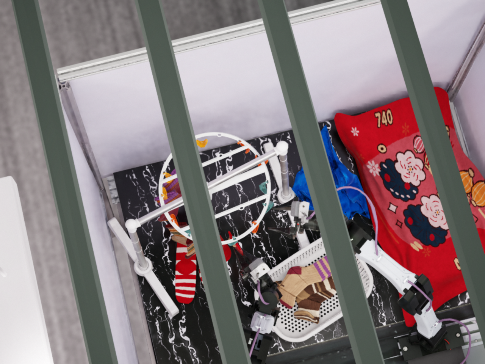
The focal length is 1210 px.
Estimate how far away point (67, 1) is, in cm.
496.0
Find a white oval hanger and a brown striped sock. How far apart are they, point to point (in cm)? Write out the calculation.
White oval hanger: at (229, 183), depth: about 346.2 cm
Brown striped sock: at (312, 309), depth: about 381.2 cm
Offset across the image: about 47.5 cm
Depth offset = 381.2 - 346.2 = 35.0 cm
Straight-line distance = sqrt(offset across the image^2 + depth offset^2) = sqrt(47.5^2 + 35.0^2) = 59.0 cm
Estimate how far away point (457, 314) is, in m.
3.866
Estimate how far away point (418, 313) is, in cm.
349.1
